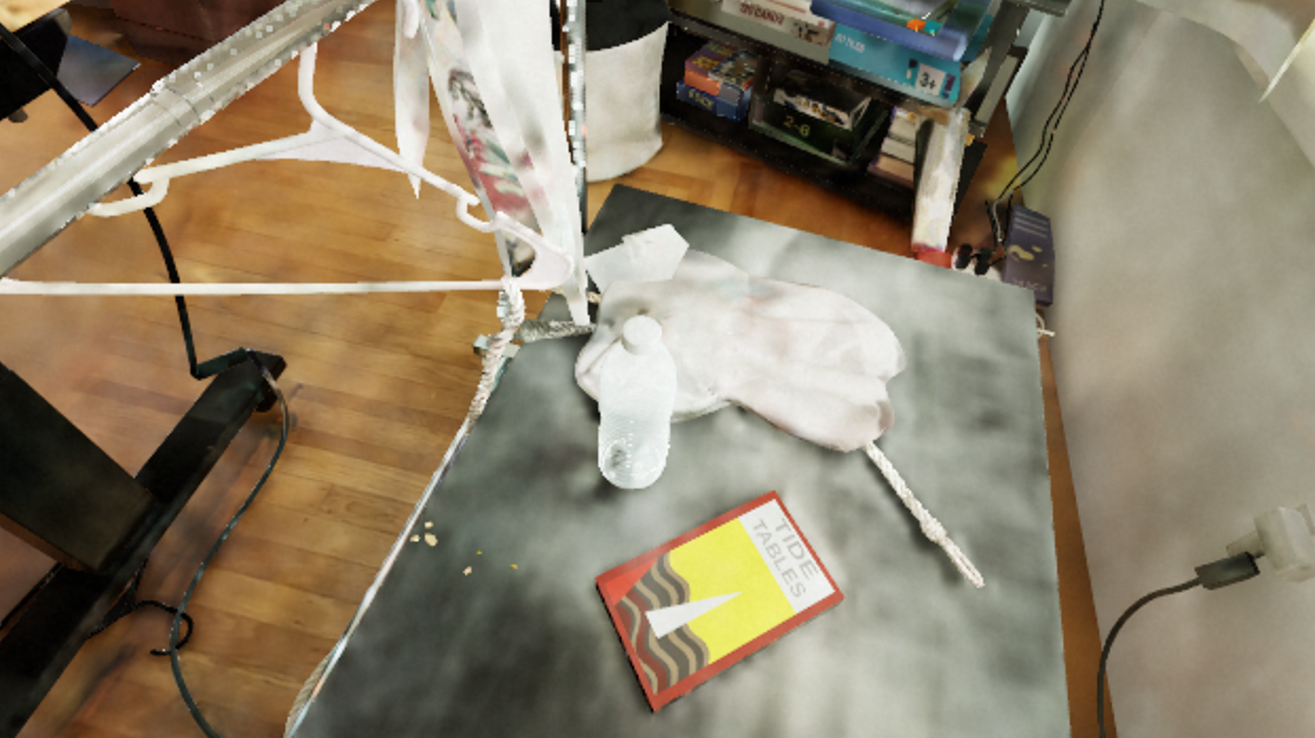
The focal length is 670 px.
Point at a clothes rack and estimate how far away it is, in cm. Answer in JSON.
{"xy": [85, 172], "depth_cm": 24.0}
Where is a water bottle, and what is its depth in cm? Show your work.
Position in the image: (639, 394)
Edges: (600, 413), (672, 413)
Span in the image = 672 - 600 = 72 px
Physical span ≈ 5.7 cm
Distance = focal length * physical span / span in the image = 670 * 5.7 / 72 = 53.0 cm
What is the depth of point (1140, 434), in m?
1.04
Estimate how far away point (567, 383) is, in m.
0.69
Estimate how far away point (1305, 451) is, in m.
0.75
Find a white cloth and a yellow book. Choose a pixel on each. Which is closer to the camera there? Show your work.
White cloth: pixel (745, 330), depth ≈ 70.3 cm
Yellow book: pixel (728, 607), depth ≈ 54.4 cm
Depths: 54.4 < 70.3
Closer to the camera: yellow book
